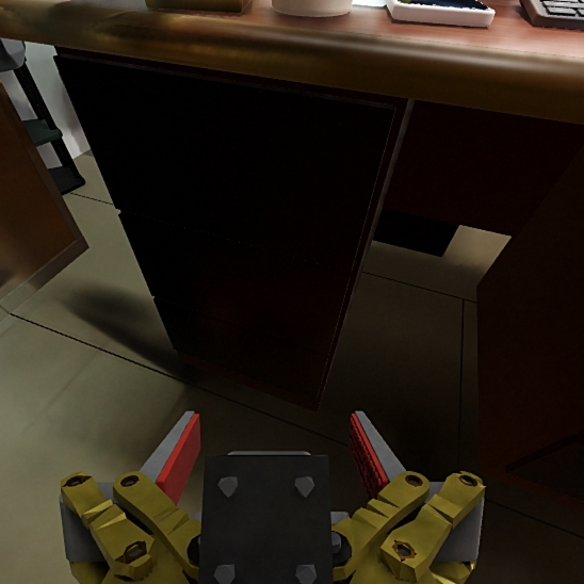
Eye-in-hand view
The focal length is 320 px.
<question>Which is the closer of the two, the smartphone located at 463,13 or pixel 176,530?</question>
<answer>Pixel 176,530</answer>
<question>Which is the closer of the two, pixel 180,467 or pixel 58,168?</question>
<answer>Pixel 180,467</answer>
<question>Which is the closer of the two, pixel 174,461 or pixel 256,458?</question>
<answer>Pixel 256,458</answer>
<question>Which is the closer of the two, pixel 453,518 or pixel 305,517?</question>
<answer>Pixel 305,517</answer>
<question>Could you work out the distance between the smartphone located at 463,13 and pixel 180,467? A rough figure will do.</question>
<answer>0.37 metres</answer>
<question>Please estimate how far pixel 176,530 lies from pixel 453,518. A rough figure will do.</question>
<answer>0.08 metres</answer>
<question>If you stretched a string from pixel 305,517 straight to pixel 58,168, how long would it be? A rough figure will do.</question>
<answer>1.90 metres</answer>
